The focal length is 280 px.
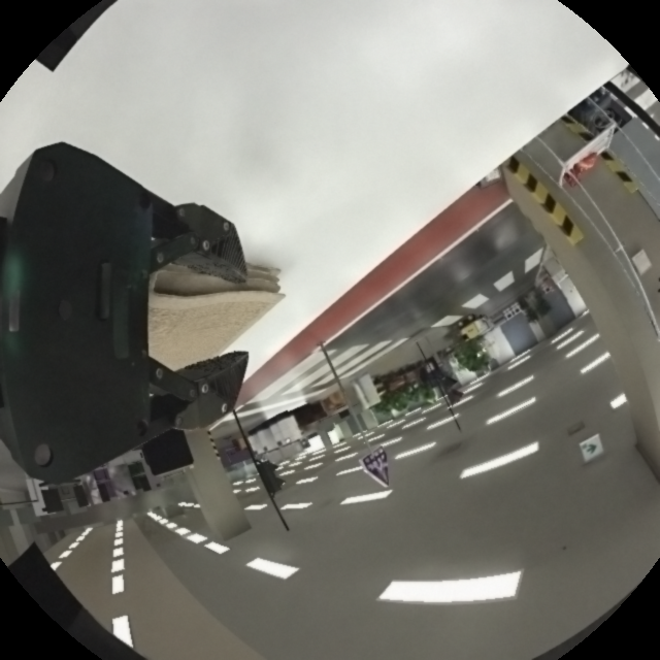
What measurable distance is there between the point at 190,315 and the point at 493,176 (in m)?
1.966

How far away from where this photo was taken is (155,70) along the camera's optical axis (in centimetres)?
8.2

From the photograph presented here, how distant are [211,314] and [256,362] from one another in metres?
0.348

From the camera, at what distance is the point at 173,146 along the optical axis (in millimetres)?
135

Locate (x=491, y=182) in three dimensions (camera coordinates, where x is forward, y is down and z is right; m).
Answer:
(1.463, -1.003, 1.094)

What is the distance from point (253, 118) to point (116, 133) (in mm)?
93

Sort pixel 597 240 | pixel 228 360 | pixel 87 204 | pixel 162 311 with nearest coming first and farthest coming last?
pixel 87 204
pixel 228 360
pixel 162 311
pixel 597 240

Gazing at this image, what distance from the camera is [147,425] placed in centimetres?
6.9

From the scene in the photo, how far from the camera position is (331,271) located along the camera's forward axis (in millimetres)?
386

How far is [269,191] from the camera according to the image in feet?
0.698

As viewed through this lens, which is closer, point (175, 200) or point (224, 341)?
point (175, 200)

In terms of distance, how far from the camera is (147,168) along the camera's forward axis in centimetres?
13.8

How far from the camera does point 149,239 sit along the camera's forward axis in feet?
0.226

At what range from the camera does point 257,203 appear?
0.220 m

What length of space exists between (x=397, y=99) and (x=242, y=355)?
0.236m

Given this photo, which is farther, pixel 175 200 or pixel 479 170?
pixel 479 170

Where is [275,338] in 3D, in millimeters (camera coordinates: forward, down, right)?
(522, 17, -104)
